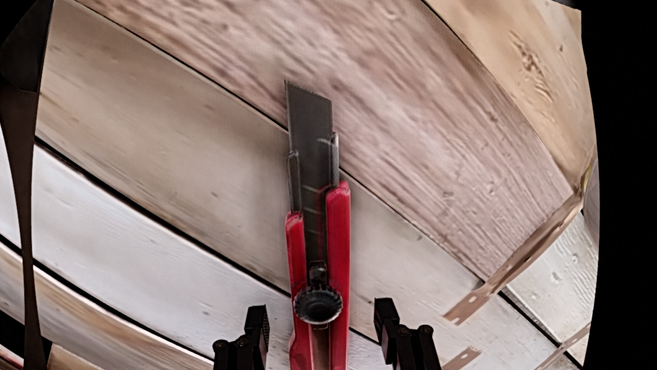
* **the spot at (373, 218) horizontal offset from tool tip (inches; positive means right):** +1
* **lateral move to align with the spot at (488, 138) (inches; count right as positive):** +3
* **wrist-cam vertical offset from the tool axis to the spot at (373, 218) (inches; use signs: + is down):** -2
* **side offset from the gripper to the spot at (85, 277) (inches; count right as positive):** -5
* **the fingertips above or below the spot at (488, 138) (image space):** below
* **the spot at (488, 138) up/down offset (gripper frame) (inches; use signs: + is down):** -4
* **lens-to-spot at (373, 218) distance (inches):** 6
